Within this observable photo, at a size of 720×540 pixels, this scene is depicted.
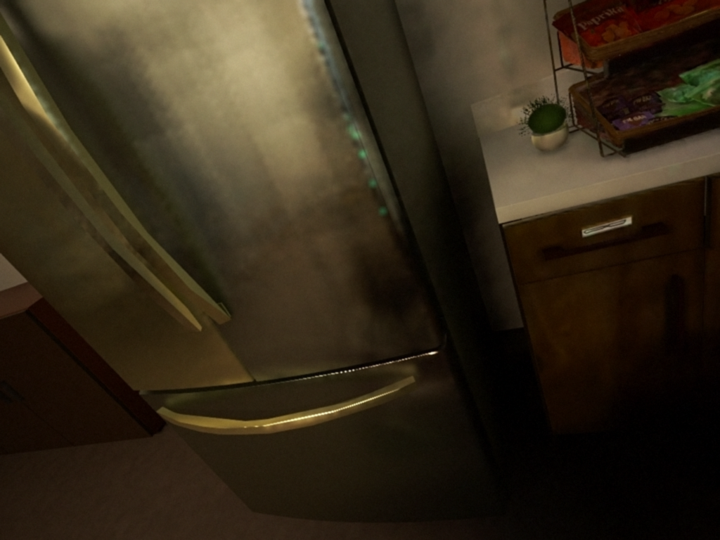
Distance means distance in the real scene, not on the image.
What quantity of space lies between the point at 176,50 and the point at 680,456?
59.08 inches

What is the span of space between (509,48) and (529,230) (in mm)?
661

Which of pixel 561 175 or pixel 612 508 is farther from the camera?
pixel 612 508

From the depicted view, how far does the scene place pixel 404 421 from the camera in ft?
2.91

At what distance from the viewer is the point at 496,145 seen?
1140 millimetres

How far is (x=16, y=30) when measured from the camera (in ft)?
1.77

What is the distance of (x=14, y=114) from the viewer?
57.4cm

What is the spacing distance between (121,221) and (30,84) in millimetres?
205

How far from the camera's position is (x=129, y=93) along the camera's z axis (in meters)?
0.56

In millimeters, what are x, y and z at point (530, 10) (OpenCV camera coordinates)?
(476, -725, 1082)

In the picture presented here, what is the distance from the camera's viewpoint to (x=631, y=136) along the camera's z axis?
0.77 metres

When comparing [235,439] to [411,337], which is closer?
[411,337]

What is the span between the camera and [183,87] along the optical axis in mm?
547

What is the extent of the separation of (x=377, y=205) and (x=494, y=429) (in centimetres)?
84.6

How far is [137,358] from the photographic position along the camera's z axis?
94.8 cm

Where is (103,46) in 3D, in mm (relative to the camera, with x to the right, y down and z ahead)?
(-353, -307, 533)

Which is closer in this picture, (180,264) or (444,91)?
(180,264)
